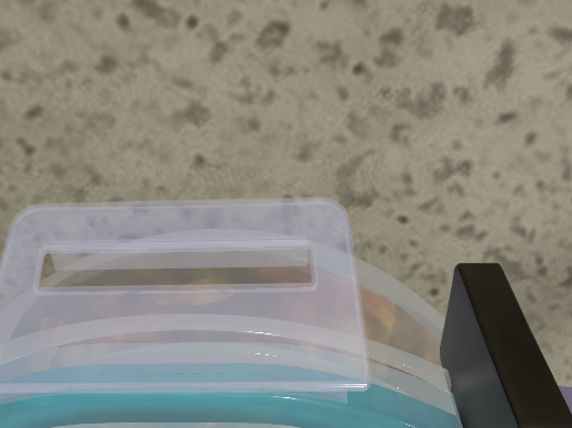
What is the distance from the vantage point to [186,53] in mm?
160

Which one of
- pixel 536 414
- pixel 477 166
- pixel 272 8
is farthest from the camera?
pixel 477 166

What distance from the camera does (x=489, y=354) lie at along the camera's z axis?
0.318ft

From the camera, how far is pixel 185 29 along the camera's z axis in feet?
0.52

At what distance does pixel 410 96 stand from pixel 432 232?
0.04 metres

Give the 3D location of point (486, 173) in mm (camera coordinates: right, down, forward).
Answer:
(51, -10, 178)

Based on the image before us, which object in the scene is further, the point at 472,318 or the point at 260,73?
the point at 260,73

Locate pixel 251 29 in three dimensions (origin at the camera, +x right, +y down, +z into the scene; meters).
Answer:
(-0.008, -0.042, 0.158)

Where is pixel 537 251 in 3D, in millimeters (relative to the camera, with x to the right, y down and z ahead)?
(68, 10, 190)

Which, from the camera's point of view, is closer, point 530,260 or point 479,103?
point 479,103

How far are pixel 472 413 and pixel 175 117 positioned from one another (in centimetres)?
10.0

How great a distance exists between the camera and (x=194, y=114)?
0.17 meters

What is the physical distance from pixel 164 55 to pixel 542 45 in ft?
0.29

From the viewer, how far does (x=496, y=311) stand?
0.10 m

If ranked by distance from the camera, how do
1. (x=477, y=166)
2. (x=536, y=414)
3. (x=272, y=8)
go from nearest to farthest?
1. (x=536, y=414)
2. (x=272, y=8)
3. (x=477, y=166)

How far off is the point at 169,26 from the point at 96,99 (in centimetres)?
2.6

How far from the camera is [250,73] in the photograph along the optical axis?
0.535 feet

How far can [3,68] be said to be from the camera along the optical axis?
162mm

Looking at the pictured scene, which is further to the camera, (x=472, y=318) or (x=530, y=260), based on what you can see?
(x=530, y=260)

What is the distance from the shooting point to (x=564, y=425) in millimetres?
85

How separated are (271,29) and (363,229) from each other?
5.9 cm

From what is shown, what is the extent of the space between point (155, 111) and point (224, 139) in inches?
0.71

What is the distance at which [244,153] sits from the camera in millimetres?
174
